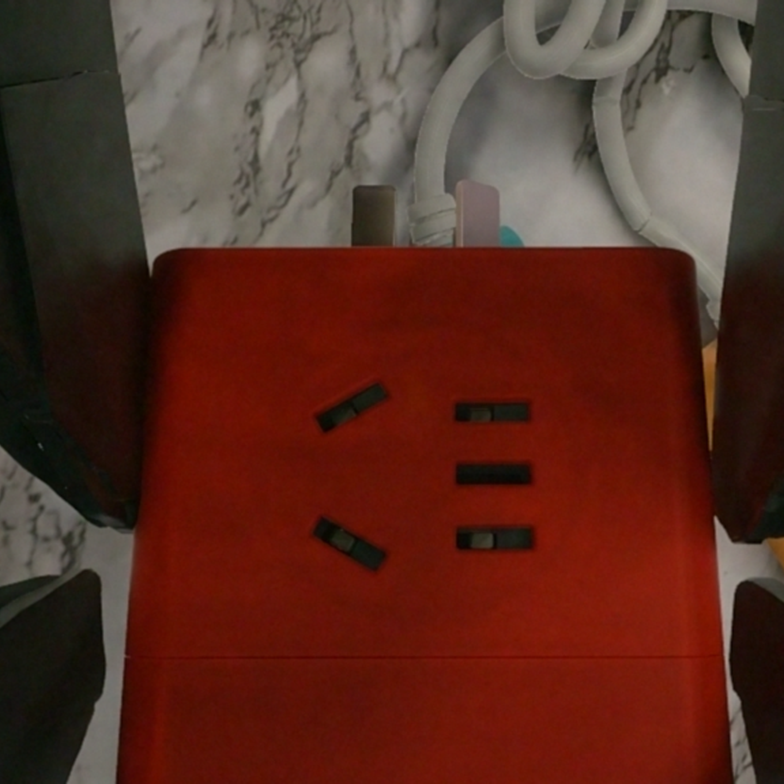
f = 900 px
can u tell if the tangled white cable @ (x=564, y=48) is left or right of gripper right
can u tell if the spot at pixel (x=300, y=61) is left or right of gripper left
can u tell if the spot at pixel (x=340, y=33) is left or right of gripper left
